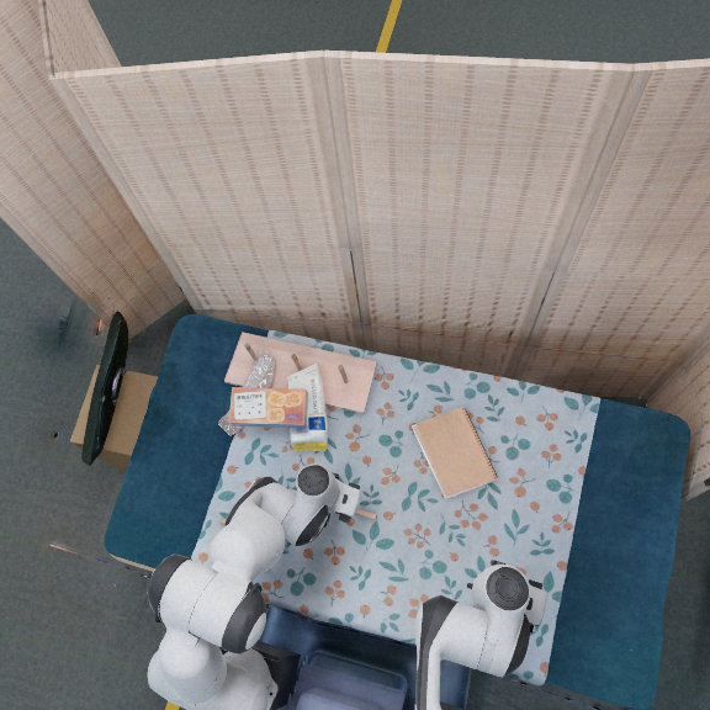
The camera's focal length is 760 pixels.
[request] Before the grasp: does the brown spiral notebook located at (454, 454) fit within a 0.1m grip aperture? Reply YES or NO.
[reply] NO
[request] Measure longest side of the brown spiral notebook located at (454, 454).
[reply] 0.21m
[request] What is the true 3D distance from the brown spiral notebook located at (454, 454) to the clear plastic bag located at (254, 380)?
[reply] 0.57m
